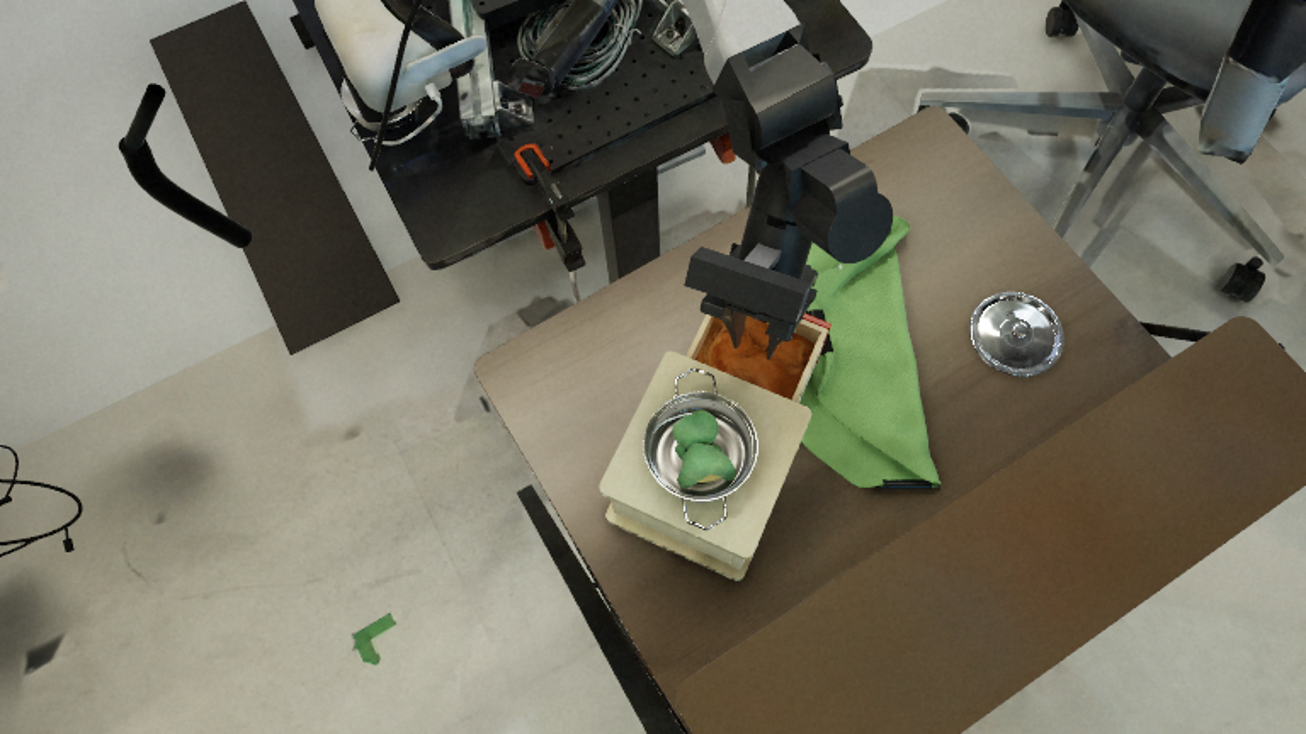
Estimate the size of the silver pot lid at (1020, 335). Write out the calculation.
Real size ≈ 9.6 cm
Opposite edges: (973, 312), (1059, 355)
Size in the image = √((1059 - 973)² + (355 - 312)²) = 96 px
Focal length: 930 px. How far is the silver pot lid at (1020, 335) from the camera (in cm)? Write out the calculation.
Depth = focal length × real size / size in the image = 930 × 9.6 / 96 = 93.0 cm
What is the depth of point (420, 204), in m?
1.055
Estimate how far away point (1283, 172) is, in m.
1.885
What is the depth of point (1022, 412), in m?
0.954
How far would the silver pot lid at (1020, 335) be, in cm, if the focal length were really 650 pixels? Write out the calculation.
Depth = focal length × real size / size in the image = 650 × 9.6 / 96 = 65.0 cm
